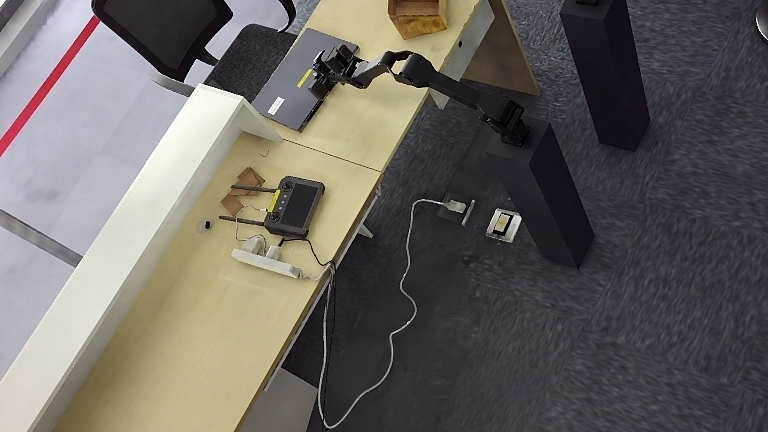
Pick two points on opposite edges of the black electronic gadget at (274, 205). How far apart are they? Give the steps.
True span ≈ 15.2 cm
Edges: (269, 232), (278, 185)
Apparent span = sqrt((278 - 269)^2 + (232 - 185)^2) = 48 px
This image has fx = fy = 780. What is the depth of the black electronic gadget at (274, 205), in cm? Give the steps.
Distance = focal length * true span / apparent span = 780 * 15.2 / 48 = 247.0 cm
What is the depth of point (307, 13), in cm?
392.6
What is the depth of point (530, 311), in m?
2.747
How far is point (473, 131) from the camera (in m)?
3.195
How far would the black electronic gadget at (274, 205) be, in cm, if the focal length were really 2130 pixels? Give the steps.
Distance = focal length * true span / apparent span = 2130 * 15.2 / 48 = 674.5 cm
